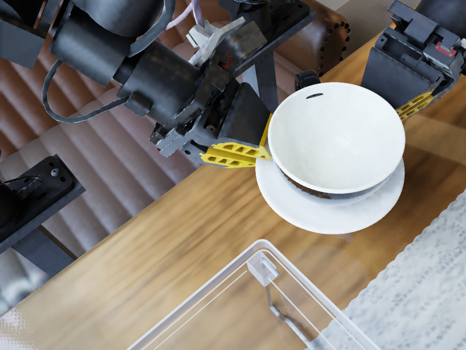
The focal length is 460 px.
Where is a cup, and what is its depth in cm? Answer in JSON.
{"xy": [339, 136], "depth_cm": 40.9}
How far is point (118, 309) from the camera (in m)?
0.526
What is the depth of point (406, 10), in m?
0.358
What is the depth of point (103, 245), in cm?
57.6
